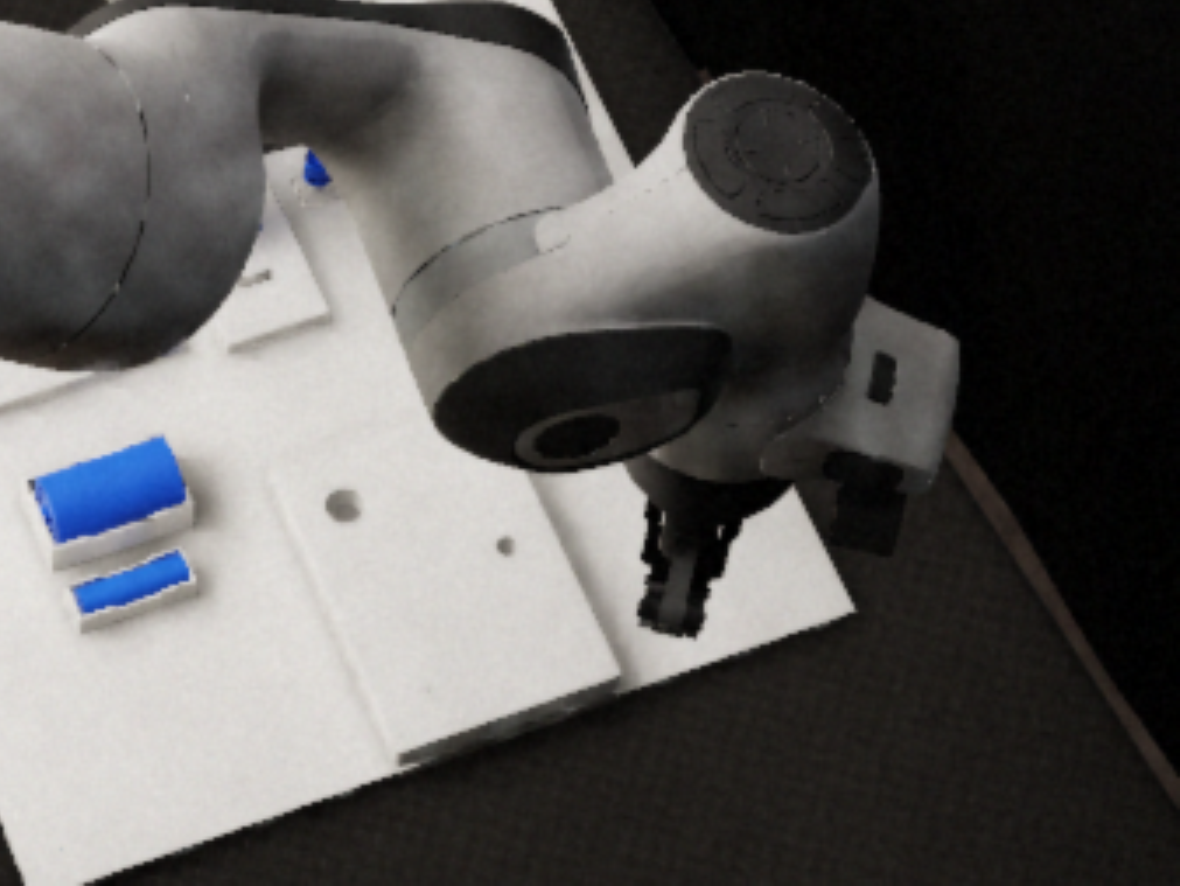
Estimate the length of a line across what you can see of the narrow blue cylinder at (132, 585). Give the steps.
Physical size ≈ 5.2 cm
Edges: (77, 605), (188, 566)
Size in the image = sqrt((188 - 77)^2 + (605 - 566)^2) = 118 px
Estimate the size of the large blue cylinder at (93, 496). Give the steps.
Physical size ≈ 6.2 cm
Edges: (42, 514), (178, 469)
Size in the image = sqrt((178 - 42)^2 + (514 - 469)^2) = 143 px
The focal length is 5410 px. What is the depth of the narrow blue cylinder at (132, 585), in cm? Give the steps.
Distance from the camera = focal length * physical size / size in the image = 5410 * 5.2 / 118 = 238.4 cm
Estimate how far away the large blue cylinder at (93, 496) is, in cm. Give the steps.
Distance from the camera = focal length * physical size / size in the image = 5410 * 6.2 / 143 = 234.6 cm
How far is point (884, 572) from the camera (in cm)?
237.9
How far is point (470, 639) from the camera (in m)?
2.335
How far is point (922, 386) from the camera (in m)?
2.061
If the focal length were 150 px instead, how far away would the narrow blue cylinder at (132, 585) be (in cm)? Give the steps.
Distance from the camera = focal length * physical size / size in the image = 150 * 5.2 / 118 = 6.6 cm
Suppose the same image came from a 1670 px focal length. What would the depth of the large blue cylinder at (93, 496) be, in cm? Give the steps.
Distance from the camera = focal length * physical size / size in the image = 1670 * 6.2 / 143 = 72.4 cm
